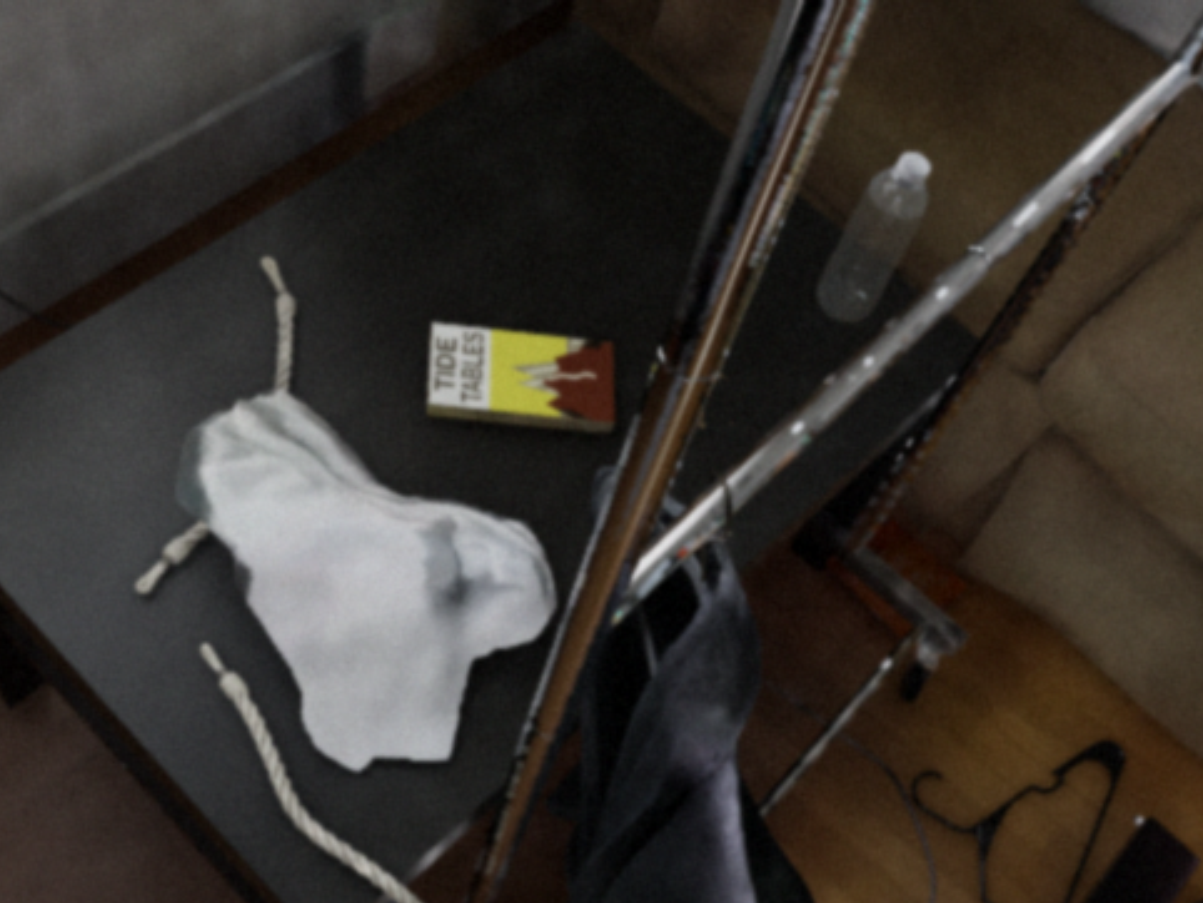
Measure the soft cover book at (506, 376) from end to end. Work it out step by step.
Physical size: about 16.8 cm
Edge pixels: (429, 369), (613, 387)
Apparent size = sqrt((613 - 429)^2 + (387 - 369)^2) = 185 px
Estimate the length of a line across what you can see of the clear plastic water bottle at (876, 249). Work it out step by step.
Physical size: about 5.9 cm
Edge pixels: (843, 233), (898, 260)
Apparent size = sqrt((898 - 843)^2 + (260 - 233)^2) = 61 px
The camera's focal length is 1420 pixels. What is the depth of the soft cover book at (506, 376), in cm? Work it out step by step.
Distance = focal length * physical size / apparent size = 1420 * 16.8 / 185 = 129.0 cm
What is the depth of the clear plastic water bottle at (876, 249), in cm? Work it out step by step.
Distance = focal length * physical size / apparent size = 1420 * 5.9 / 61 = 137.3 cm
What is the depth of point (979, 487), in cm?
177.0
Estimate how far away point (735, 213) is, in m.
0.462
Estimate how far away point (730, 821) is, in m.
0.821
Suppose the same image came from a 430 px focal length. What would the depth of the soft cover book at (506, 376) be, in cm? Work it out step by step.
Distance = focal length * physical size / apparent size = 430 * 16.8 / 185 = 39.0 cm
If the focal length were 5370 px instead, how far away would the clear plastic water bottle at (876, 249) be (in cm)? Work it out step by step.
Distance = focal length * physical size / apparent size = 5370 * 5.9 / 61 = 519.4 cm
